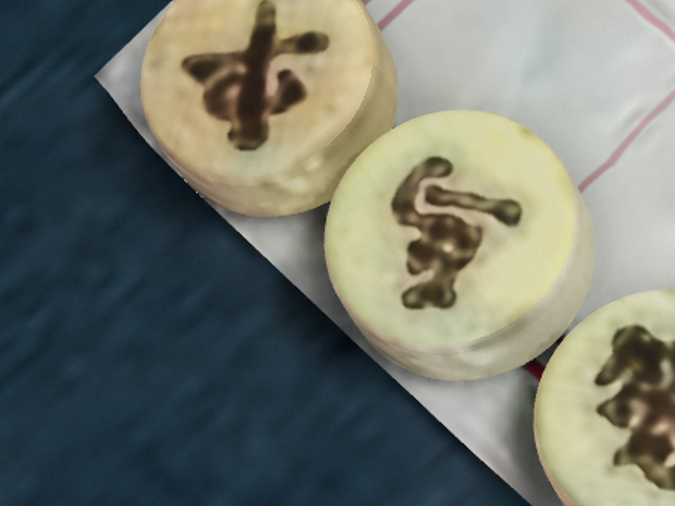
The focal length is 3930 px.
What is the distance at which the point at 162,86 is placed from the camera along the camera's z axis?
38.9cm

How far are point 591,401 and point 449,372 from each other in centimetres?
1.8

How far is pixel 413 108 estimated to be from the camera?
39.4cm

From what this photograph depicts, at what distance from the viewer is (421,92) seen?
39.4cm

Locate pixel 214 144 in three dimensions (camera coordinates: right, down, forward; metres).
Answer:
(-0.012, -0.011, 0.385)

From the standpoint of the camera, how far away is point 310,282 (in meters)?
0.389

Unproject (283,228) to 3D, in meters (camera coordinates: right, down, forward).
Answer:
(-0.005, -0.002, 0.392)

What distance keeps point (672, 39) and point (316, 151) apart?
38 mm

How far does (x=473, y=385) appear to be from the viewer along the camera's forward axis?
14.99 inches

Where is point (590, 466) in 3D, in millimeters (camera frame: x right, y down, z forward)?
(23, 20, 362)

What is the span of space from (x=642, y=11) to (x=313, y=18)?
3.3cm

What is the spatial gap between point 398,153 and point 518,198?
0.52 inches

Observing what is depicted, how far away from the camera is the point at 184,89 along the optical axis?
0.389 meters

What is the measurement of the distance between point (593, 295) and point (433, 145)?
0.070 feet

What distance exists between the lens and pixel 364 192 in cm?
38.0

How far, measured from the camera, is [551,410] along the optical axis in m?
0.365

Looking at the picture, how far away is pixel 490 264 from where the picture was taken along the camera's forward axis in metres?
0.373

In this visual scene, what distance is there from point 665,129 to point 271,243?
41mm
